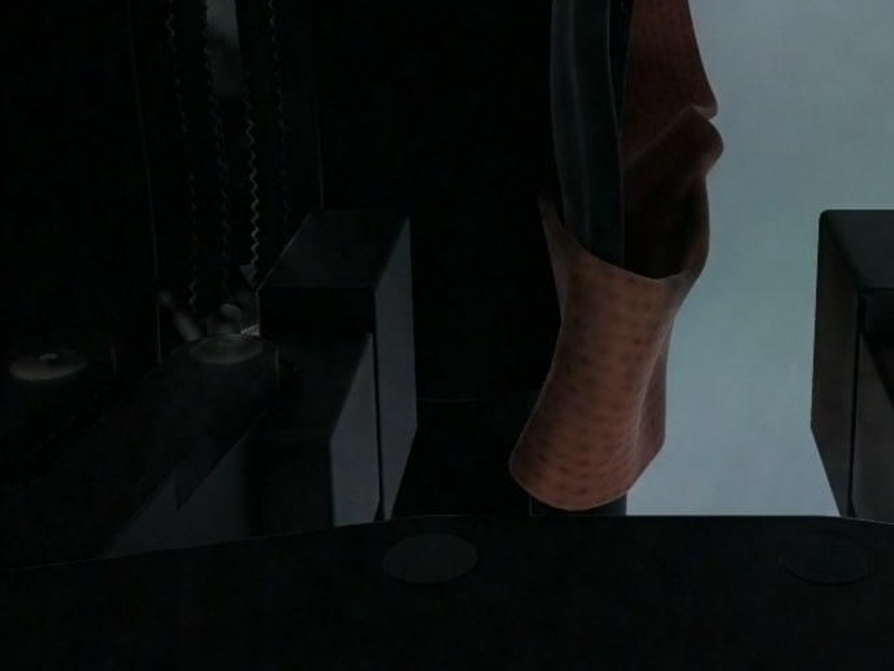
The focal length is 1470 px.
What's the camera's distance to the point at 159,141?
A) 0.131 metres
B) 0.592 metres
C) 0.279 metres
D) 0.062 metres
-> A
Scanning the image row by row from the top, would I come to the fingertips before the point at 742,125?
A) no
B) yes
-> A
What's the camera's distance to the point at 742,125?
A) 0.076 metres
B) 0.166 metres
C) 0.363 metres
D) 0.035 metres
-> C
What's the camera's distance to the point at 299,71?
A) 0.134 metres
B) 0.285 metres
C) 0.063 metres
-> A
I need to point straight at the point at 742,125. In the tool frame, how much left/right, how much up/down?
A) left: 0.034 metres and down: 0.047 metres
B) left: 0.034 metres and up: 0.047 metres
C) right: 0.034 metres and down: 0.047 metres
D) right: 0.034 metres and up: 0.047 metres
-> C
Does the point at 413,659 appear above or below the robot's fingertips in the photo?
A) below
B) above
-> A
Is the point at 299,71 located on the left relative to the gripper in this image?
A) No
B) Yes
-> B
